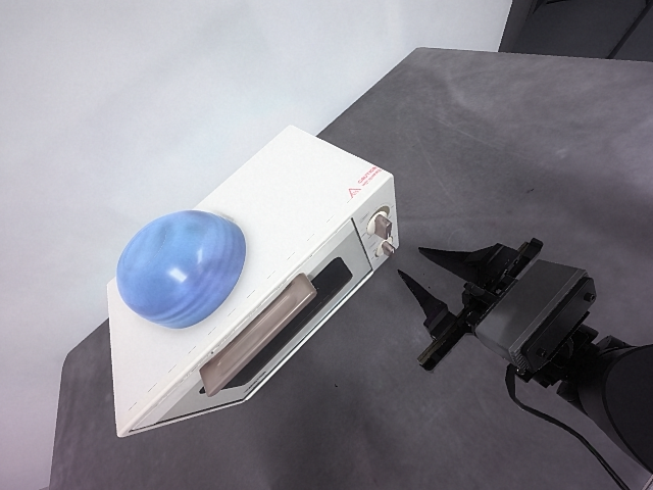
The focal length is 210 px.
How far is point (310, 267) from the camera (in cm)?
22.4
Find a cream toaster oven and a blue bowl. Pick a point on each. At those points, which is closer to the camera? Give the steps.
Cream toaster oven: at (303, 208), depth ≈ 23.4 cm
Blue bowl: at (186, 277), depth ≈ 18.5 cm
Comparison: 18.5 < 23.4
Closer: blue bowl
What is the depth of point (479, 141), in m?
0.440
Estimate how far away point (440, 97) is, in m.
0.539
